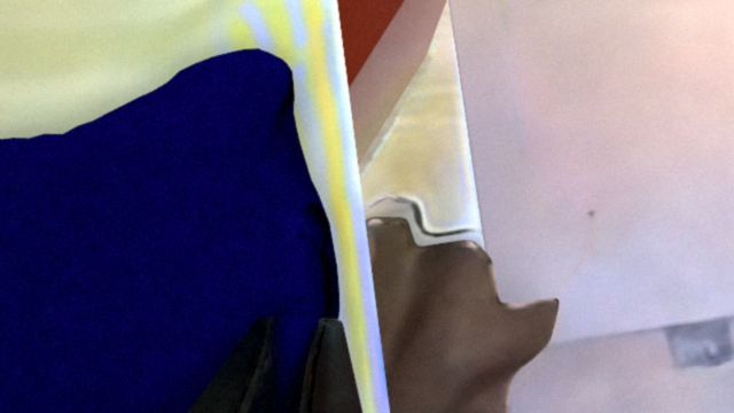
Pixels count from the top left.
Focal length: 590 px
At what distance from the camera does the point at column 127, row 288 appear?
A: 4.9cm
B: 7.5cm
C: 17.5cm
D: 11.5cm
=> D: 11.5cm
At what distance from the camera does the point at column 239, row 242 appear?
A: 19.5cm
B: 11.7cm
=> B: 11.7cm
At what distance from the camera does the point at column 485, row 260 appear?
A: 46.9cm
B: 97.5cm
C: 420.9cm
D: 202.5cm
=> A: 46.9cm
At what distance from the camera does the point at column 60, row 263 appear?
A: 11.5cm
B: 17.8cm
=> A: 11.5cm
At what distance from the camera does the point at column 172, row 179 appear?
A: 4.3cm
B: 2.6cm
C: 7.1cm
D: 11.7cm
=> D: 11.7cm
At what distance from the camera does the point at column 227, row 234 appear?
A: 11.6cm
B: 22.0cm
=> A: 11.6cm
